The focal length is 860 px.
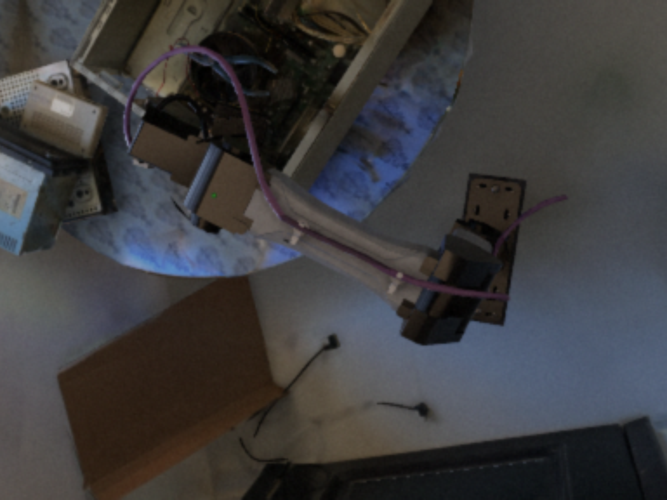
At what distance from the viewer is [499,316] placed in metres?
1.230

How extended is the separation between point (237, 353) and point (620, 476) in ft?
2.802

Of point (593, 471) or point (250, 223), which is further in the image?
point (593, 471)

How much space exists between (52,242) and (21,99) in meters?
0.229

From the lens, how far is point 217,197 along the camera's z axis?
79.9 centimetres

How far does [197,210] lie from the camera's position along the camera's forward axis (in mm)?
805

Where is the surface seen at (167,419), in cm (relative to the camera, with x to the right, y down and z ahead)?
(-34.4, 35.2, 177.8)

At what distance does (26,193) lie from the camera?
4.085ft

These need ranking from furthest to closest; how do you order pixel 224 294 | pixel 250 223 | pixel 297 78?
1. pixel 224 294
2. pixel 297 78
3. pixel 250 223

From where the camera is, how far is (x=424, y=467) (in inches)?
75.02

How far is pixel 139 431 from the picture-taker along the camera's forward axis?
1713 mm

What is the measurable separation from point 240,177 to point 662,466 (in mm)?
1163

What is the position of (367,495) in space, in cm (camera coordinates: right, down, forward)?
(7.1, 51.8, 181.8)

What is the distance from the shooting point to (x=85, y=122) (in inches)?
50.84

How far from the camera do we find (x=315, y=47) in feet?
4.086

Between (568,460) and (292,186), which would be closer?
(292,186)

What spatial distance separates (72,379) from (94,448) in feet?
0.458
